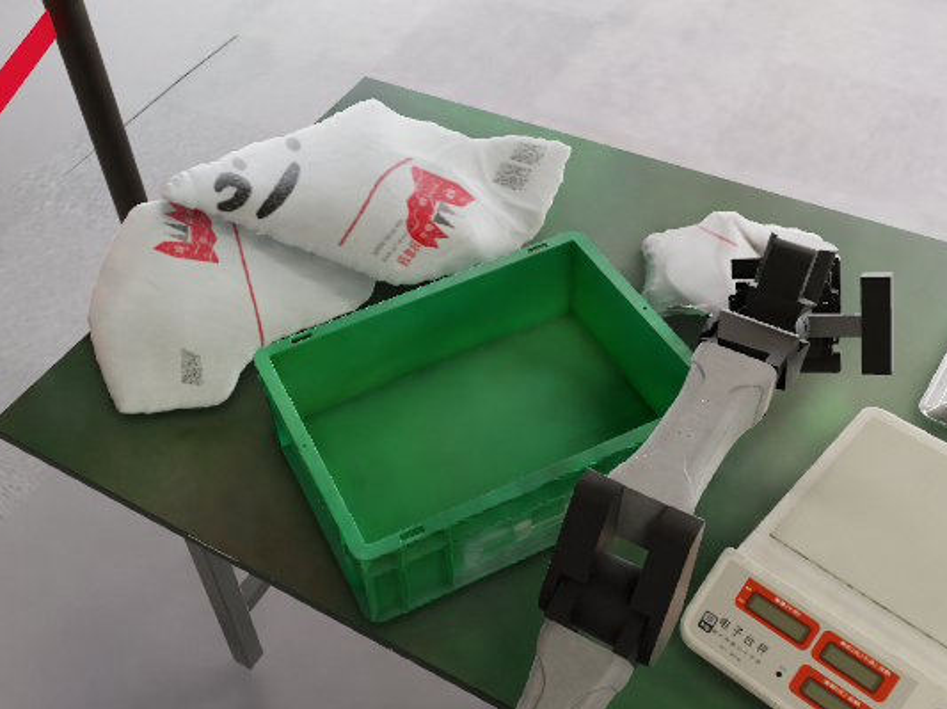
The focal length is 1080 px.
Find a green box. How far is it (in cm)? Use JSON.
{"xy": [395, 400], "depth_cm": 122.0}
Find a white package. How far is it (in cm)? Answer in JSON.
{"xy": [400, 187], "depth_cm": 134.7}
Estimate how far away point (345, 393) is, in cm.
121.9
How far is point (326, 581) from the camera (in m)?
1.074
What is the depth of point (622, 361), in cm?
120.7
